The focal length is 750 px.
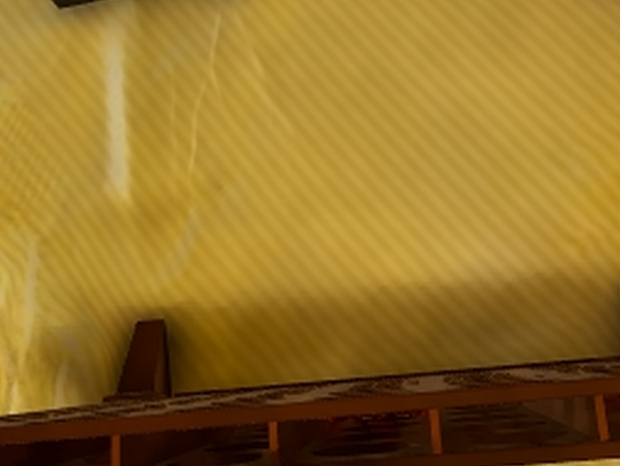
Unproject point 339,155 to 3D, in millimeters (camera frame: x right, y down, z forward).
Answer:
(17, -43, 418)

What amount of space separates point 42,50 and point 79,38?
2.1 cm

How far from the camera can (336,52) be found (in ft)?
1.390

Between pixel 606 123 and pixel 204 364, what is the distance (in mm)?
255

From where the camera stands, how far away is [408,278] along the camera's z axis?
399 millimetres

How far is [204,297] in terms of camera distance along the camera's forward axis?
423 mm

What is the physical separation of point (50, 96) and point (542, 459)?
358mm

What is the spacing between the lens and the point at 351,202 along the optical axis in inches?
16.24

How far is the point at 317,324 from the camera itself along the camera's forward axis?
40.8 centimetres

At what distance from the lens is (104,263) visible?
1.372 ft

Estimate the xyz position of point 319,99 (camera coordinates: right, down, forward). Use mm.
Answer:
(6, -76, 423)

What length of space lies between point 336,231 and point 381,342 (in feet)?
0.211

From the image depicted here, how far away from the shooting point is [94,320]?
0.404 m

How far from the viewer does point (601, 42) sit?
1.300ft

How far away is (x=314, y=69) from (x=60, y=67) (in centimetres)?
14.5

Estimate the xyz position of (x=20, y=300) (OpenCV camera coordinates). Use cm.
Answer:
(-14.2, 3.3, 38.7)

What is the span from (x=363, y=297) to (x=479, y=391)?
243mm

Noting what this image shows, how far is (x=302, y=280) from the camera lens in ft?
1.359
